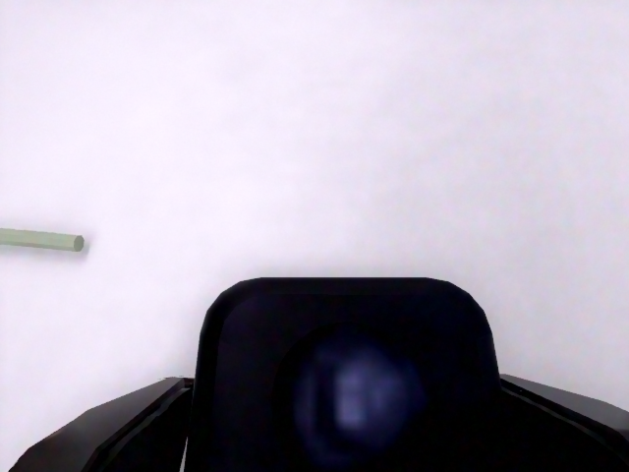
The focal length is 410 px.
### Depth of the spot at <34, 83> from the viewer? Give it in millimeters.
107 millimeters

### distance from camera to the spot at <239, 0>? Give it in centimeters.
12 centimeters

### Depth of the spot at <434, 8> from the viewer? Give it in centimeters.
12 centimeters

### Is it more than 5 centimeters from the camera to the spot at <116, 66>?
Yes

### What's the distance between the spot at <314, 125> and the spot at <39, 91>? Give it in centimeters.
7 centimeters

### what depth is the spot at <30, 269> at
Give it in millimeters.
86 millimeters

